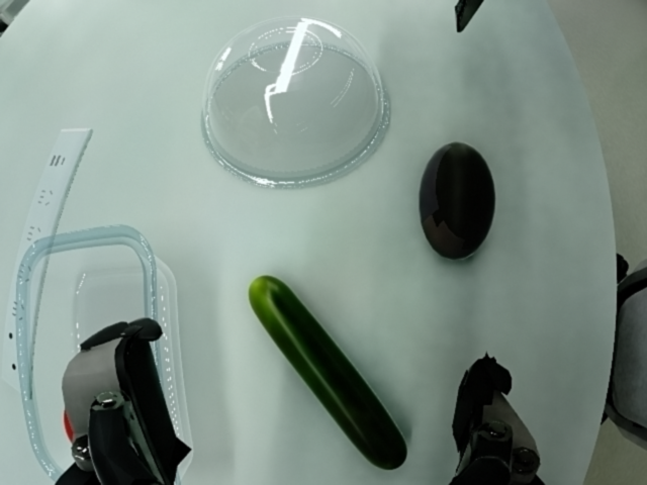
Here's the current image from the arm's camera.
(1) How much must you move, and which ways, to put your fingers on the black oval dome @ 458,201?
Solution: 96 mm to the right / 61 mm up / 97 mm forward
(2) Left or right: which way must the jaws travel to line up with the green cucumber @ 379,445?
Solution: right
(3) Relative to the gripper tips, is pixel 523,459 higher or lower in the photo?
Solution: lower
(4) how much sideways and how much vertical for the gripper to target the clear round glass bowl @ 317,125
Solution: 0 mm to the right / 110 mm up
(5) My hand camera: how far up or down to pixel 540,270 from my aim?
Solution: 7 mm up
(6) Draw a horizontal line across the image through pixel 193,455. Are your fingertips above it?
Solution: yes
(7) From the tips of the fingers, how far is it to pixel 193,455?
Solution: 170 mm
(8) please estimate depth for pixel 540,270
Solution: 225 mm
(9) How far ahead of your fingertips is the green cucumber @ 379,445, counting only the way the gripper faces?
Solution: 36 mm
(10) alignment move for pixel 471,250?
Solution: 110 mm to the right / 27 mm up
